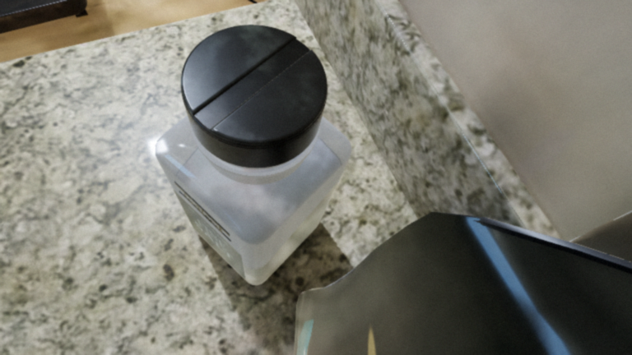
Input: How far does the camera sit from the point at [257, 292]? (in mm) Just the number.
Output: 283
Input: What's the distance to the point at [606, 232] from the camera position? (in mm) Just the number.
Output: 126
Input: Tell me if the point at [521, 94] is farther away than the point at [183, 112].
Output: No.
